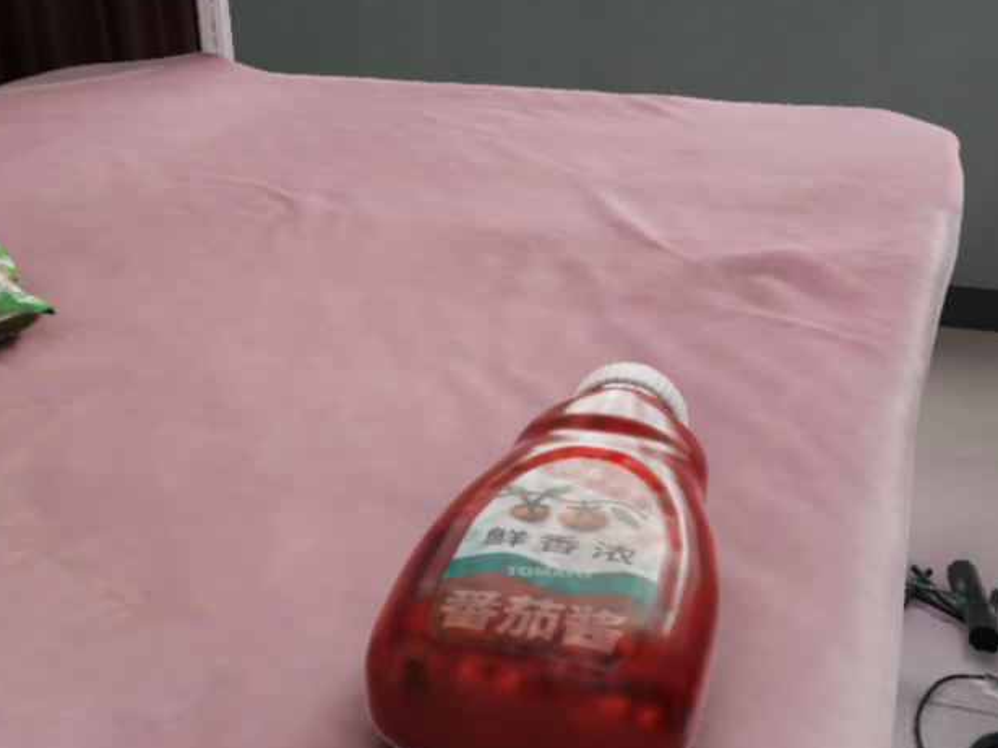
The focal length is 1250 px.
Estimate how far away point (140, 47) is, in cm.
120.3
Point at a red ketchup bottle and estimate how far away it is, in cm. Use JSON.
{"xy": [513, 644], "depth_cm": 27.3}
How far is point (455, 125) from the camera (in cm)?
85.8
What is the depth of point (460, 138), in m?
0.824
